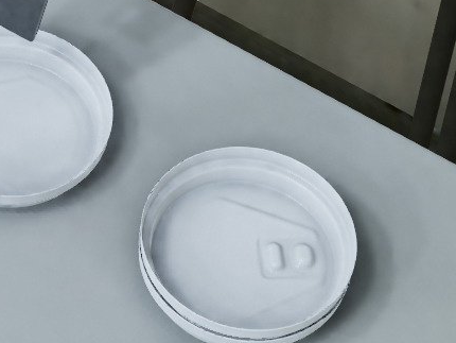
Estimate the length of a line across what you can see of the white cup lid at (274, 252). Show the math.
True size ≈ 9.3 cm
Opposite edges: (144, 209), (350, 278)
Size in the image = √((350 - 144)² + (278 - 209)²) = 217 px
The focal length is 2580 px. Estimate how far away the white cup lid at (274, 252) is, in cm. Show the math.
Depth = focal length × true size / size in the image = 2580 × 9.3 / 217 = 110.6 cm
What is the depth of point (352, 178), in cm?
115.3
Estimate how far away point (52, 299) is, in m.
1.11
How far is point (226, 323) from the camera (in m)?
1.09
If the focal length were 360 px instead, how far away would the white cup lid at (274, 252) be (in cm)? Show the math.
Depth = focal length × true size / size in the image = 360 × 9.3 / 217 = 15.4 cm
